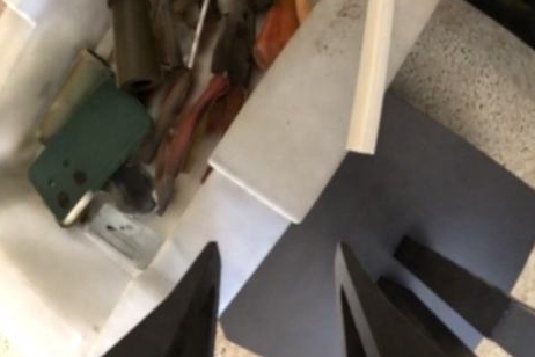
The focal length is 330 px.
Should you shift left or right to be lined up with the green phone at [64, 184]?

left

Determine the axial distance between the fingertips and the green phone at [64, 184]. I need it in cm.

14.5cm

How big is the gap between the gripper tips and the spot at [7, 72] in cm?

31.4cm

